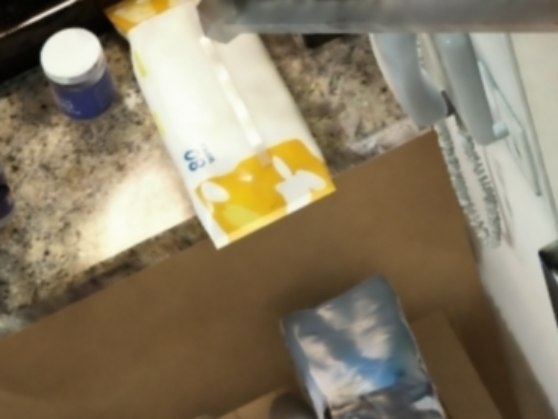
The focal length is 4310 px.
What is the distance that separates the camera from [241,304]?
15.533 feet

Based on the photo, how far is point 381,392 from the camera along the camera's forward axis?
463.7 centimetres

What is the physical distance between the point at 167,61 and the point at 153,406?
0.448 meters

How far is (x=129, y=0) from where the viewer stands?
4647mm

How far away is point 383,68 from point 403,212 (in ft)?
1.826

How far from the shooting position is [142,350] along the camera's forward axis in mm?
4721

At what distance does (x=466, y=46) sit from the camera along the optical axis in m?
4.102

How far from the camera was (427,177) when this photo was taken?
4.703m

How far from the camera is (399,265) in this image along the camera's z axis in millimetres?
4805

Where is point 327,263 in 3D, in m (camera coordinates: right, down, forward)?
(0.053, 0.060, 4.745)

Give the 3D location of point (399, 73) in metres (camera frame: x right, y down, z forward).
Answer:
(0.117, -0.131, 4.162)

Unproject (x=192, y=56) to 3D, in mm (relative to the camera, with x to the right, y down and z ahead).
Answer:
(-91, -161, 4561)

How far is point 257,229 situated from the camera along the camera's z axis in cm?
445.9

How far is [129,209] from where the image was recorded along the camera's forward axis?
178.60 inches
